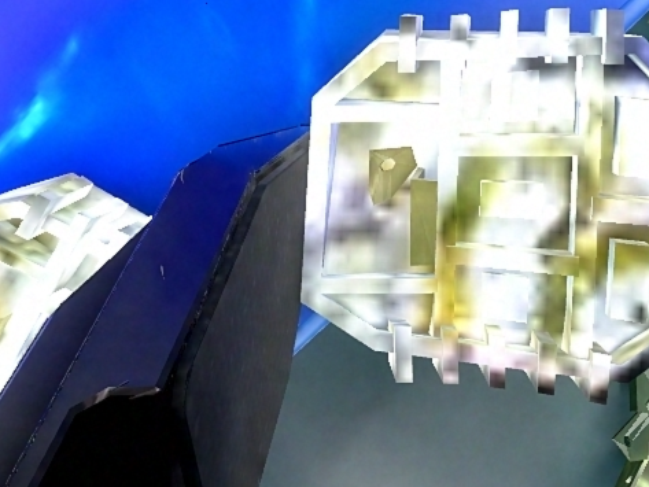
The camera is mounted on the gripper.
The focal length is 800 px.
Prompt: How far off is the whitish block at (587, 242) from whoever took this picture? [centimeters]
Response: 9.1cm

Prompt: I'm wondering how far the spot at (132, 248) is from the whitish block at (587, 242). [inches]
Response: 2.0in

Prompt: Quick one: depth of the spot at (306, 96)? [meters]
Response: 0.123m

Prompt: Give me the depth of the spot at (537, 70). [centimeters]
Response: 9.0cm

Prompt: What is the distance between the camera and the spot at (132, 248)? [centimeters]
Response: 7.9cm

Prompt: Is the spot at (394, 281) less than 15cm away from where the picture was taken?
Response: Yes

